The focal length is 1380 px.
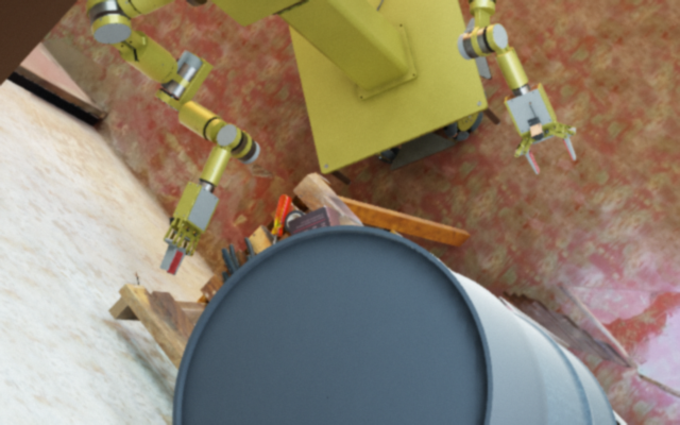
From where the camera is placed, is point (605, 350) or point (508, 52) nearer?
point (508, 52)

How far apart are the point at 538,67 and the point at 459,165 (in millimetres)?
356

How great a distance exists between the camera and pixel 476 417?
89.60 inches

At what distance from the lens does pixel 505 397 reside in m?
2.326

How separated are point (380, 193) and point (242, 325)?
1.557 m

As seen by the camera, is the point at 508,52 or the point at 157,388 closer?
the point at 157,388

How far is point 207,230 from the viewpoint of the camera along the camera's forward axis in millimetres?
4262

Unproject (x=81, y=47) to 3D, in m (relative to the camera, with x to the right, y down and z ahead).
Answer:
(-0.882, -0.563, 4.713)

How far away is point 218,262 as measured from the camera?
4209 mm

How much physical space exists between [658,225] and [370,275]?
4.696ft

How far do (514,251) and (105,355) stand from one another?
1.330m

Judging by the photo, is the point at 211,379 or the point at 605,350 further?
the point at 605,350

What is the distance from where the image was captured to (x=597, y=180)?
12.295 feet

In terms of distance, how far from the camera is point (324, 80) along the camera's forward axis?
3.892 meters

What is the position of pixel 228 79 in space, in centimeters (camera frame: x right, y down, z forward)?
(-35.3, -42.4, 439.7)

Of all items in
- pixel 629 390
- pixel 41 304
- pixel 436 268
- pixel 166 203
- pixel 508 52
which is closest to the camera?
pixel 436 268

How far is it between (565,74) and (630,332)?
76.9 cm

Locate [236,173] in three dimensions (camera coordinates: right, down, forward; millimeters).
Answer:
(-320, -120, 4277)

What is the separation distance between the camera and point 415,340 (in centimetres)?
236.4

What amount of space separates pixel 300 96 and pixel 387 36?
63.5cm

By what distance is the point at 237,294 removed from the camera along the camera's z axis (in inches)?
100.37

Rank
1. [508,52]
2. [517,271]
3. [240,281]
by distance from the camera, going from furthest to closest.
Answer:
[517,271] → [508,52] → [240,281]

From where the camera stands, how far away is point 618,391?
355.2 centimetres
